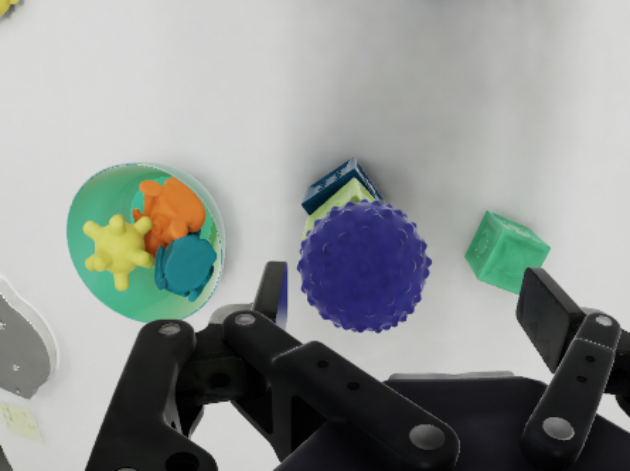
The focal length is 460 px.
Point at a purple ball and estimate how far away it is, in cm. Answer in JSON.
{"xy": [377, 266], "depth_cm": 25.4}
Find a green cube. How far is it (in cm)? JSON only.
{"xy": [510, 242], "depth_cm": 38.4}
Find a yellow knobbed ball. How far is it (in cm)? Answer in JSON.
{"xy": [128, 239], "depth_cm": 38.2}
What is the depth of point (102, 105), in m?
0.41
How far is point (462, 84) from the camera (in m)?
0.38
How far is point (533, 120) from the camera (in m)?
0.39
